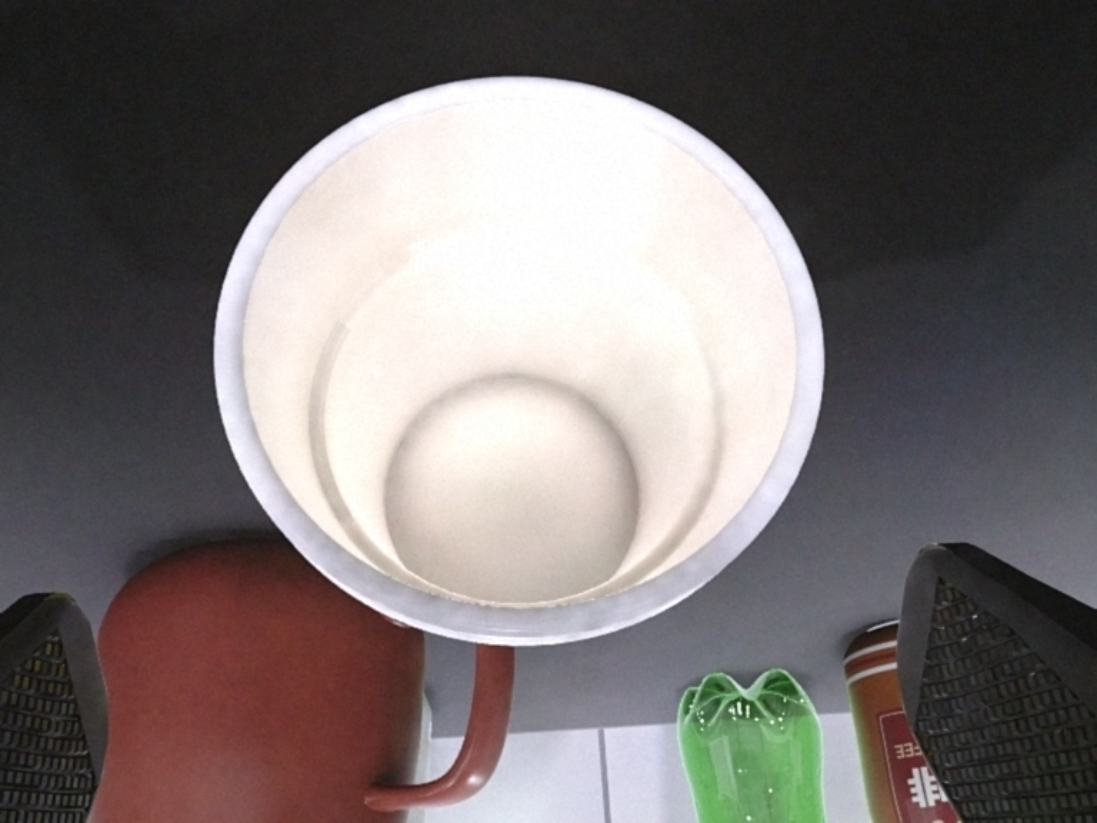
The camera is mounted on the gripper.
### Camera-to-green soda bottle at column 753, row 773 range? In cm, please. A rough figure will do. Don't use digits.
forty-two centimetres

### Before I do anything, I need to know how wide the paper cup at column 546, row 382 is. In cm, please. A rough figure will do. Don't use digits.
seven centimetres

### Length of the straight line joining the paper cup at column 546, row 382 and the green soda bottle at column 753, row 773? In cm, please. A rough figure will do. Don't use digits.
twenty-eight centimetres

